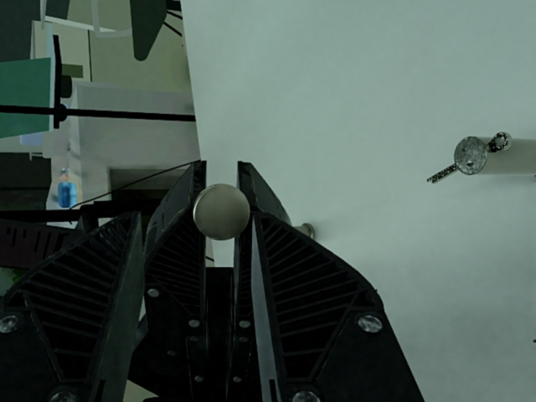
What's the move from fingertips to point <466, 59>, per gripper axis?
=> Right by 0.166 m / up by 0.008 m / forward by 0.210 m
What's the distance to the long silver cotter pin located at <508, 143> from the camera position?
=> 0.235 m
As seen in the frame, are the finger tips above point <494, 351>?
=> Yes
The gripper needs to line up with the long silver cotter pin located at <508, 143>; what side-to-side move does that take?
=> Right by 0.139 m
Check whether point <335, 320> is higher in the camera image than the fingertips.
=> No
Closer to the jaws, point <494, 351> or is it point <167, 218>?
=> Point <167, 218>
